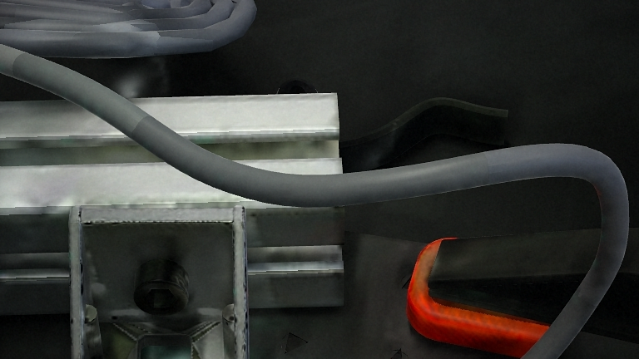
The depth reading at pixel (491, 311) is 14.4 inches.
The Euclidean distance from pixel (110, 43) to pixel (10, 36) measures 0.9 inches.
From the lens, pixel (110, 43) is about 14.0 inches away.
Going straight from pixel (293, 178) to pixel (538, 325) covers 3.9 inches.
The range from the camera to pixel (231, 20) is 15.5 inches.
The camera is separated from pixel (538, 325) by 14.0 inches.
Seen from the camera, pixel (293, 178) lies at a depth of 11.1 inches.
